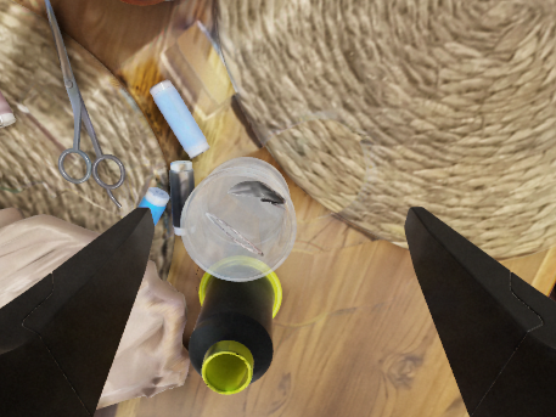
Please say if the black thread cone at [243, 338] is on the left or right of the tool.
Left.
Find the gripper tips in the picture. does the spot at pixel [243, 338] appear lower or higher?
Lower.
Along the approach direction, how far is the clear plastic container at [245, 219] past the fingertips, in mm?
~88 millimeters.
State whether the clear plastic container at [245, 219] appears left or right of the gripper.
Left.
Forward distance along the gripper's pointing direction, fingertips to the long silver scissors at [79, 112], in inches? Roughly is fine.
~5 inches.
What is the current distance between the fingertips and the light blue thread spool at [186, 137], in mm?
~139 millimeters.
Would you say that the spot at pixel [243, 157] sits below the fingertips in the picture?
No.
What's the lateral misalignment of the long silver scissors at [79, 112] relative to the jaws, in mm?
Left: 138 millimeters.
